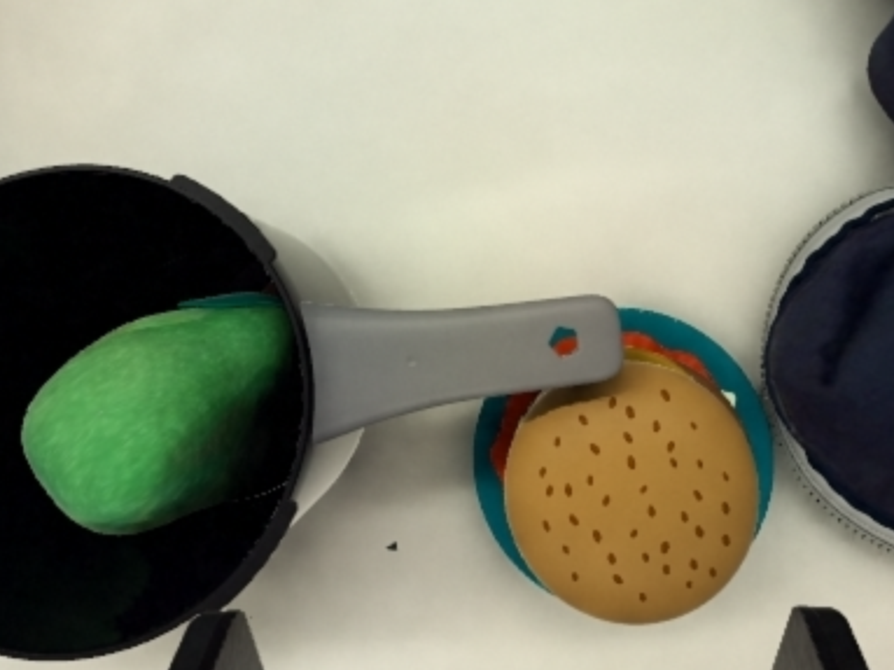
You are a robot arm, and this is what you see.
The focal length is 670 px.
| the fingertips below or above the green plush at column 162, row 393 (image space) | Below |
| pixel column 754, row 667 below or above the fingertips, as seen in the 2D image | Below |
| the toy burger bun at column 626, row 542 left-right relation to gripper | Right |
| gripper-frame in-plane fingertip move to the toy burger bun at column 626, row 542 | 3cm right; 4cm down |
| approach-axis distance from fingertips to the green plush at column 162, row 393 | 7cm |
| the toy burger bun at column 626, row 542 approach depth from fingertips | 4cm |
